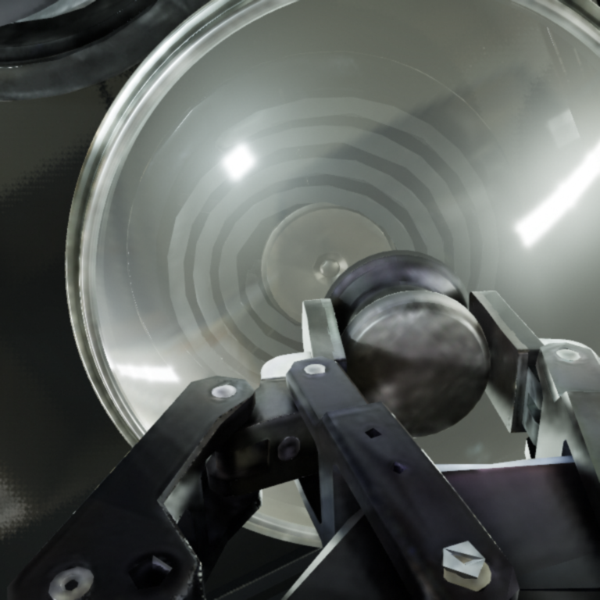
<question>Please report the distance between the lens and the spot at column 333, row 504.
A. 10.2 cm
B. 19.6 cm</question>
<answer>A</answer>
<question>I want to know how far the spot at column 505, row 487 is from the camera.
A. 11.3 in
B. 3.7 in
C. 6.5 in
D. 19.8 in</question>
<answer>B</answer>
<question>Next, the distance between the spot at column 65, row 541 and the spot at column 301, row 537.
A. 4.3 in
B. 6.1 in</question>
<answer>B</answer>
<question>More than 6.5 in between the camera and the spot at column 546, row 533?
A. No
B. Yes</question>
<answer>A</answer>
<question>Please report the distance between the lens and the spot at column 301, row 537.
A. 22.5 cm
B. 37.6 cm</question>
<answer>A</answer>
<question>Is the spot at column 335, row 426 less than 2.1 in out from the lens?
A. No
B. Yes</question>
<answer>A</answer>
